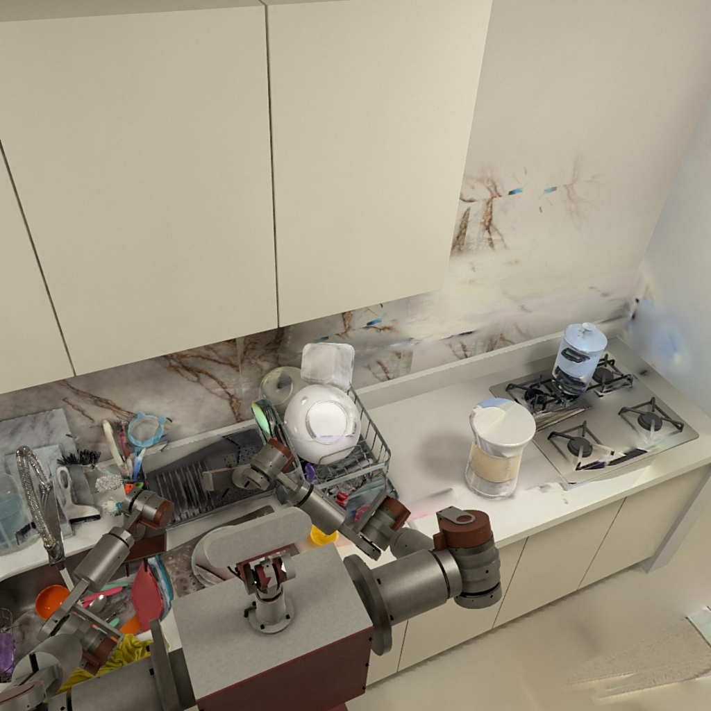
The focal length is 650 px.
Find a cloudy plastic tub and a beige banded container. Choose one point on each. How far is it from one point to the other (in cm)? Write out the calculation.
Cloudy plastic tub: pixel (314, 362), depth ≈ 188.5 cm
Beige banded container: pixel (487, 461), depth ≈ 196.0 cm
Offset across the image ≈ 59.2 cm
Depth offset = 196.0 − 188.5 = 7.5 cm
Straight-line distance = √(offset across the image² + depth offset²) = √(59.2² + 7.5²) = 59.7 cm
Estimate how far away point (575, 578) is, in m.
2.58
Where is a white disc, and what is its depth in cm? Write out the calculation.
Position in the image: (516, 428)
Edge pixels: (474, 404), (524, 446)
Apparent size = √((524 − 474)² + (446 − 404)²) = 65 px
Real size ≈ 19.3 cm
Distance = focal length × real size ÷ apparent size = 650 × 19.3 ÷ 65 = 193.0 cm
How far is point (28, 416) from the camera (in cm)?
174.5
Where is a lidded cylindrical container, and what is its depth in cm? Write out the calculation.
Position in the image: (584, 350)
Edge pixels: (561, 391), (591, 323)
Apparent size = √((591 − 561)² + (391 − 323)²) = 74 px
Real size ≈ 27.5 cm
Distance = focal length × real size ÷ apparent size = 650 × 27.5 ÷ 74 = 241.6 cm
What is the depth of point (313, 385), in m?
1.91
